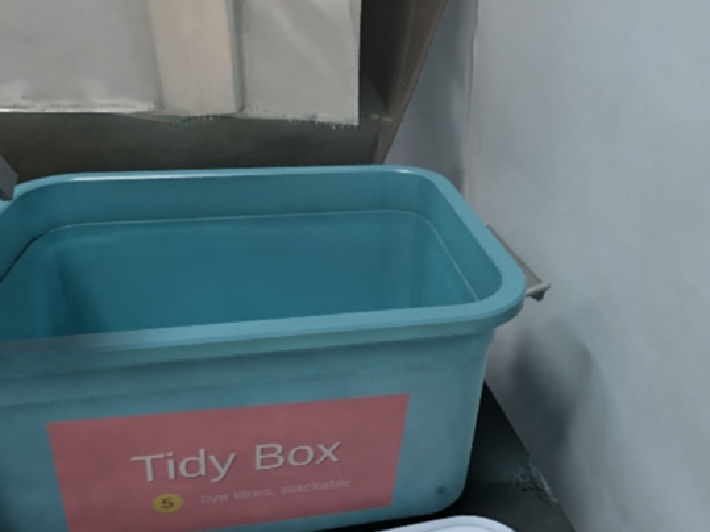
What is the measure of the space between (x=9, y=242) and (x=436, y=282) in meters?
0.250

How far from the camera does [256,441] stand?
28.7cm

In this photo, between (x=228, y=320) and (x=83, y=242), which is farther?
(x=228, y=320)

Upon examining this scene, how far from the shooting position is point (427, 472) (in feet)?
1.041

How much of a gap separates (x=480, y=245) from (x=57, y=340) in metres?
0.196

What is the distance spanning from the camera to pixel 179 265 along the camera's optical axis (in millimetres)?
421

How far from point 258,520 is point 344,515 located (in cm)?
4.3

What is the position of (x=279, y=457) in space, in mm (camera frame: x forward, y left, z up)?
(294, 35, -90)

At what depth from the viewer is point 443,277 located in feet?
1.242

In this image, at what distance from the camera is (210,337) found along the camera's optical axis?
0.239m

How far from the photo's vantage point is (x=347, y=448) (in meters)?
0.298

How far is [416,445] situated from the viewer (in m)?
0.306

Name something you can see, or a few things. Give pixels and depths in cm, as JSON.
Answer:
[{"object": "teal storage bin", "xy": [299, 383], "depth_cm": 27.2}]

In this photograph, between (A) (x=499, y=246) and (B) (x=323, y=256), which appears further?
(B) (x=323, y=256)

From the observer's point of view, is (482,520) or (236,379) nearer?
(236,379)

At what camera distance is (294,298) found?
443 mm

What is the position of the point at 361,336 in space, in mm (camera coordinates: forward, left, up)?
(247, -3, -28)

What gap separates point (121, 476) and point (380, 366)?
0.125 m
